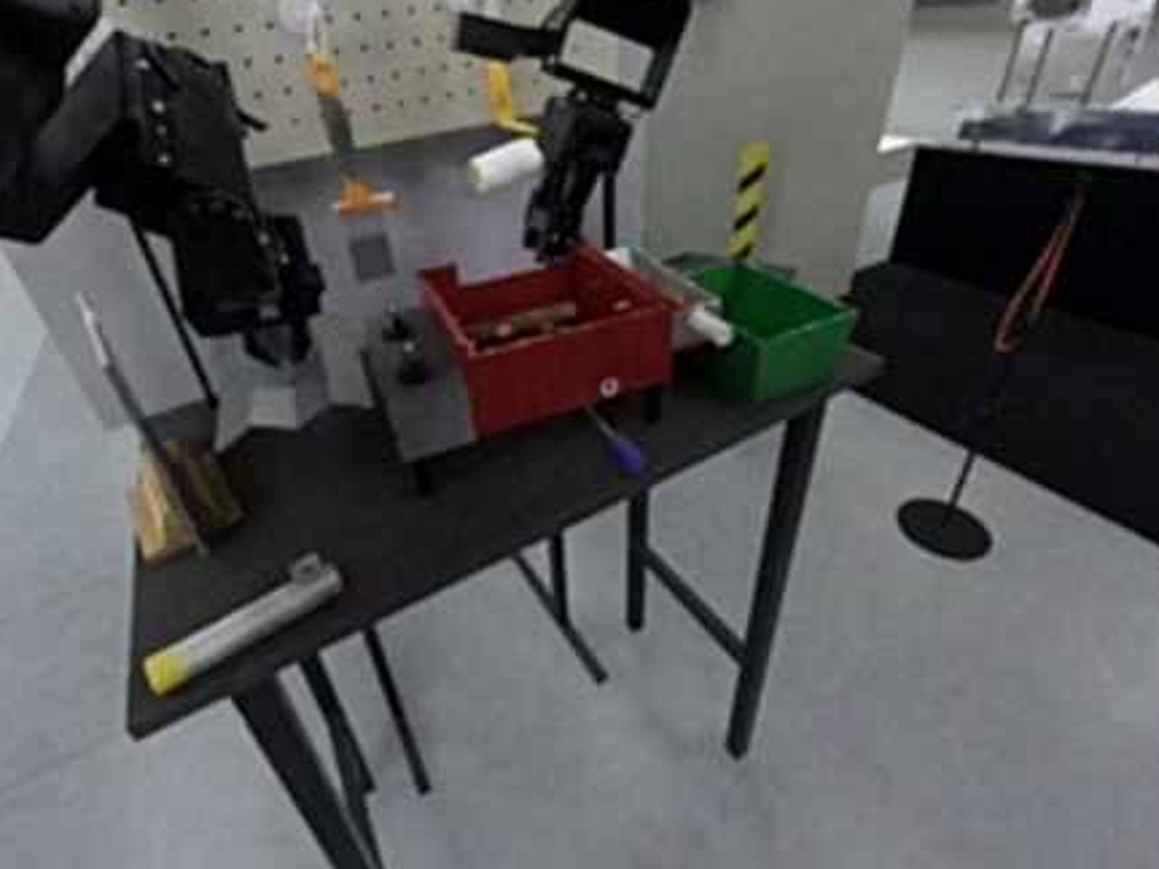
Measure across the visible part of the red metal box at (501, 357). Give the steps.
Physical size ≈ 27.2 cm
Opposite edges: (384, 395), (677, 301)
Size in the image = √((677 - 384)² + (395 - 301)²) = 308 px
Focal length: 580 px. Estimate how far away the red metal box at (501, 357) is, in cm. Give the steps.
Distance from the camera = focal length · physical size / size in the image = 580 · 27.2 / 308 = 51.2 cm
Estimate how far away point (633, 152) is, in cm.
86.9
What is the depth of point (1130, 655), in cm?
117.5
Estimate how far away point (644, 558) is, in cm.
115.6
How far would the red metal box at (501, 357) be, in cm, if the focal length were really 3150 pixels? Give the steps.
Distance from the camera = focal length · physical size / size in the image = 3150 · 27.2 / 308 = 278.2 cm
